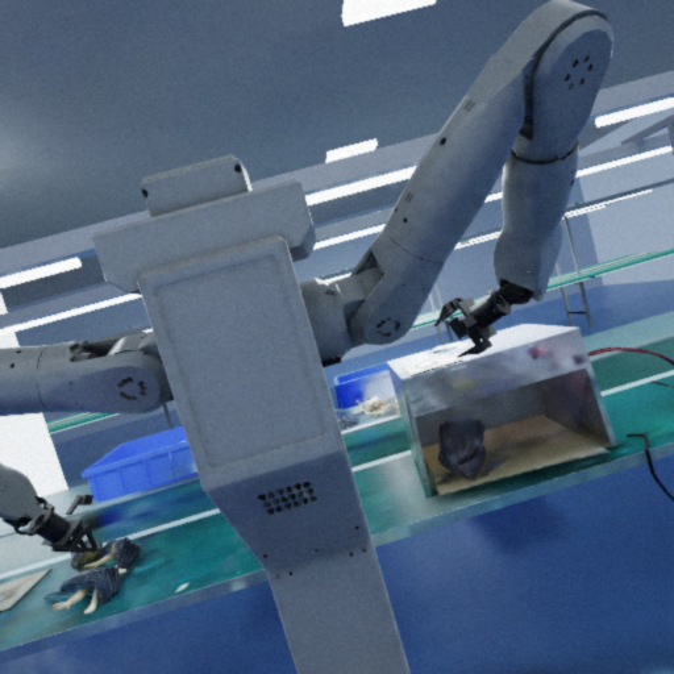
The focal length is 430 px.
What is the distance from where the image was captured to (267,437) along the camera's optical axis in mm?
537

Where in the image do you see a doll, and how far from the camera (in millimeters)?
[83, 581], 1084 millimeters

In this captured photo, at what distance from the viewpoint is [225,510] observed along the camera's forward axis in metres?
0.569

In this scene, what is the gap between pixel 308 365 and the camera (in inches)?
20.97

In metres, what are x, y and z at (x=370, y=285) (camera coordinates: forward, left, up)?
(0.731, -0.057, 0.088)

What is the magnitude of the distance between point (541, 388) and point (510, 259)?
747 millimetres

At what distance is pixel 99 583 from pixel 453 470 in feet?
3.076

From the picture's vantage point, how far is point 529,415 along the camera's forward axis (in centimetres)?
140.4

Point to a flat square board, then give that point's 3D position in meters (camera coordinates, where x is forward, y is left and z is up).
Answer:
(7,600), at (1.193, 0.908, -0.727)

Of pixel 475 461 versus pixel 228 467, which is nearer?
pixel 228 467

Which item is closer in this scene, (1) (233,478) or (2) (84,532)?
(1) (233,478)

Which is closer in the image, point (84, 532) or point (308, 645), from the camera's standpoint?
point (308, 645)

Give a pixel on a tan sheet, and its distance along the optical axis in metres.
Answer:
(557, 446), 1.156 metres

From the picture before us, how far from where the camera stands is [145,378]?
2.312ft

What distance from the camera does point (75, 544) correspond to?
1092 mm

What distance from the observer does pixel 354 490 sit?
24.14 inches

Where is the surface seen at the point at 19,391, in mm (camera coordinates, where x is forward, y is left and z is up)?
(680, 499, -86)

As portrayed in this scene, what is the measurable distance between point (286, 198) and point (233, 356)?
203 mm

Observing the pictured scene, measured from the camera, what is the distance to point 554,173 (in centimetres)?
62.6

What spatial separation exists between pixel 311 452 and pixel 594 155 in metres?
2.231
